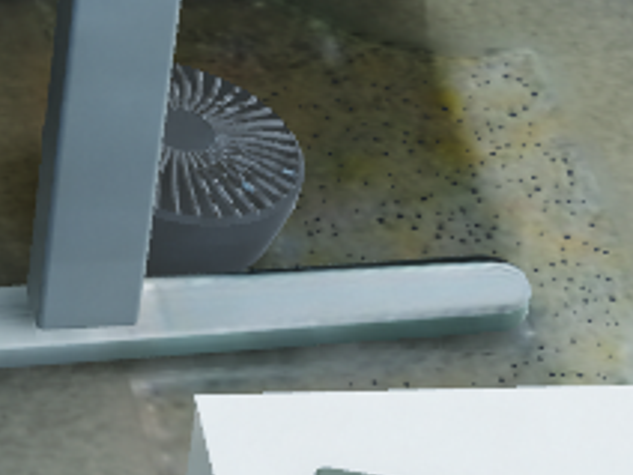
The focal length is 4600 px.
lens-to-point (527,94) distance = 3.84 m
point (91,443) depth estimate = 3.43 m
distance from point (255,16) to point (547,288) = 0.40 m
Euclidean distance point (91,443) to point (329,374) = 0.21 m
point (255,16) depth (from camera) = 3.87 m
